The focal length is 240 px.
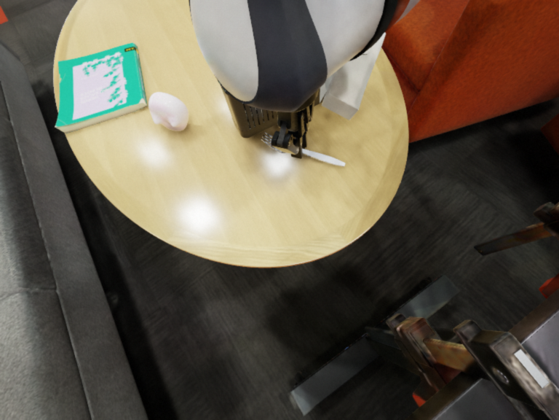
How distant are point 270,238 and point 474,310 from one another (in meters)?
0.846

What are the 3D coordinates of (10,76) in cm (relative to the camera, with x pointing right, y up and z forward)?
(-116.6, 57.6, 105.1)

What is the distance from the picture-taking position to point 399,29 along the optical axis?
0.757m

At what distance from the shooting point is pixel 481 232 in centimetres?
91.6

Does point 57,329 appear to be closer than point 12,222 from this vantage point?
Yes

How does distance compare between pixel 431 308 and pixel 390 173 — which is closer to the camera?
pixel 390 173

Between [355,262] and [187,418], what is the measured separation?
750mm

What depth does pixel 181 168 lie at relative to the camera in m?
0.469

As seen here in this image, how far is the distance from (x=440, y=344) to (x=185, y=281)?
912mm

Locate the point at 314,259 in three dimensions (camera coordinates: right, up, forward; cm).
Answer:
(5.5, -7.7, 37.9)

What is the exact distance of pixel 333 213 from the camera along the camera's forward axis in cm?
40.7

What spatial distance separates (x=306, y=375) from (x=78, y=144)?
86.0 cm

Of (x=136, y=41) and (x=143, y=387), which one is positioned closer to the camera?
(x=136, y=41)

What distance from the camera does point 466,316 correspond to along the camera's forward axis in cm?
81.2

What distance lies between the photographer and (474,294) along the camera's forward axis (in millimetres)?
836

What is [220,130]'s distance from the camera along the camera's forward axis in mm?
499

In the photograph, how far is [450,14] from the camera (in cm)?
74.6
